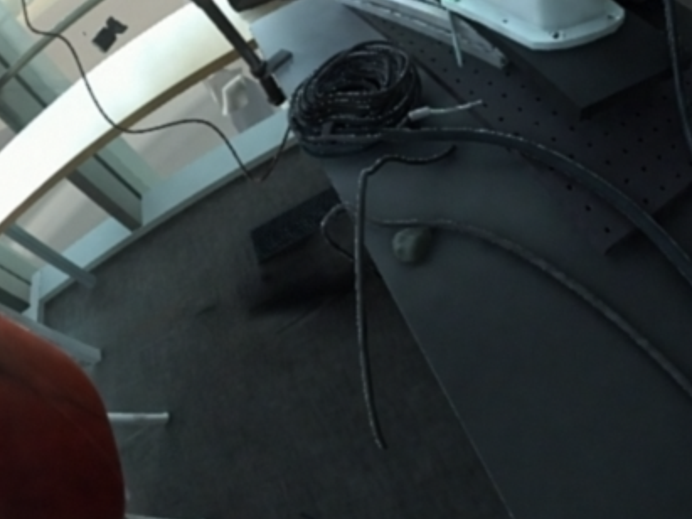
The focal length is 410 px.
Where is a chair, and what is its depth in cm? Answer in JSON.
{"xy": [27, 396], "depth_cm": 54.4}
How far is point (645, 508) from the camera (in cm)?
19.8
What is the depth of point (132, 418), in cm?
103.7
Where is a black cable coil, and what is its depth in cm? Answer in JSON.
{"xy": [320, 98], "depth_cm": 40.7}
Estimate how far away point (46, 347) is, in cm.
71.5
